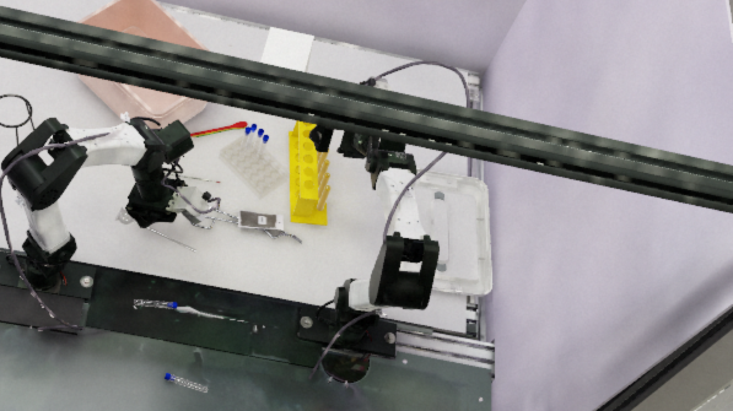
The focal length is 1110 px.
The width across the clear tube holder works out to 9 cm.
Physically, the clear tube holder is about 14 cm in length.
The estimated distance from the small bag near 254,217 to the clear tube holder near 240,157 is 14 cm.
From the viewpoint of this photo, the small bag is 229 cm away.
